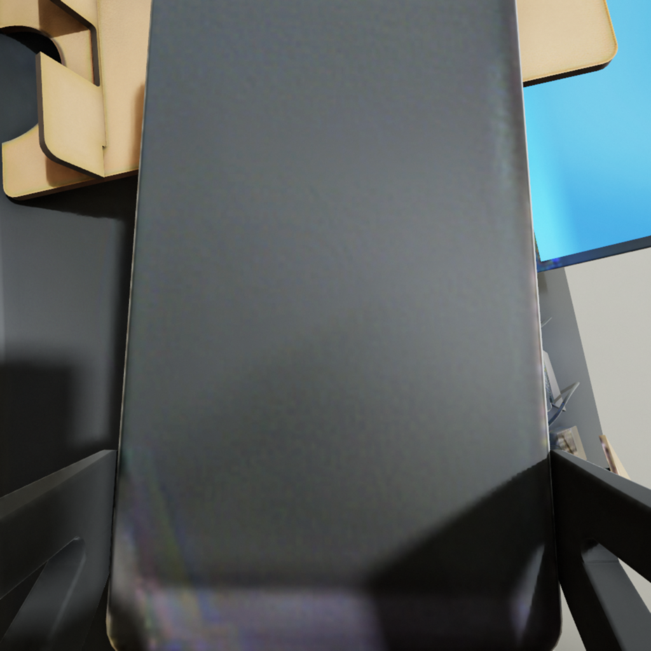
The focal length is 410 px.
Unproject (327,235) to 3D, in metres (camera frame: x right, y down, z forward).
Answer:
(0.000, -0.017, 0.078)

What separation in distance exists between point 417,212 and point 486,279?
1.8 centimetres

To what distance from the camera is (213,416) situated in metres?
0.074

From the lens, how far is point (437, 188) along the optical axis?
0.079 m

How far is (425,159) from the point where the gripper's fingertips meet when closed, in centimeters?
6.4

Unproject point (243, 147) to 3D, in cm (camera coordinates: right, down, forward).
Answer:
(-1.6, -3.5, 8.0)

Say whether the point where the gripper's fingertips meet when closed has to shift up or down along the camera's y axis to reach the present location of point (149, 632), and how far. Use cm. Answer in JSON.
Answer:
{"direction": "down", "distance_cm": 2.4}

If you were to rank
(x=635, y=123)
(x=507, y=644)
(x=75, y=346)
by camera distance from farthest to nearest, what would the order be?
(x=635, y=123), (x=75, y=346), (x=507, y=644)

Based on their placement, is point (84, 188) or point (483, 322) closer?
point (483, 322)

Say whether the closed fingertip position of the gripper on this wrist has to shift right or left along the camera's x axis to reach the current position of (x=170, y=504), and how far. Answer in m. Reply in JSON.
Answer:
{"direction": "left", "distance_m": 0.029}

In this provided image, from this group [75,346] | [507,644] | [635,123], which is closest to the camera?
[507,644]

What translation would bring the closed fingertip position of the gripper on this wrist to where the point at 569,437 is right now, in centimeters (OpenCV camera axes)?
(27.1, 9.5, 37.4)

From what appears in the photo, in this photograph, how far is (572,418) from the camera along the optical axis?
1.710 feet

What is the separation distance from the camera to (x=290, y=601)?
0.231ft

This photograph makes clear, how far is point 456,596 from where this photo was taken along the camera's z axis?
71 mm

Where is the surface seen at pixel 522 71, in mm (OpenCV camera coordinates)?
(57, -74, 118)

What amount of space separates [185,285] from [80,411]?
0.330 ft

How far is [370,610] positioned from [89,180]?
147 mm

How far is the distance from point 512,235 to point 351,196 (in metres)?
0.032

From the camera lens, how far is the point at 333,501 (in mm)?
72

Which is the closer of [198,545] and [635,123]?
[198,545]

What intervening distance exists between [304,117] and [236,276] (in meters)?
0.035

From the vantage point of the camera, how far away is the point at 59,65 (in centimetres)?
12.7

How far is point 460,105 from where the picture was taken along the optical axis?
81 mm

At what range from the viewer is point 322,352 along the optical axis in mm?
75

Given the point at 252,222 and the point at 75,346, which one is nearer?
the point at 252,222
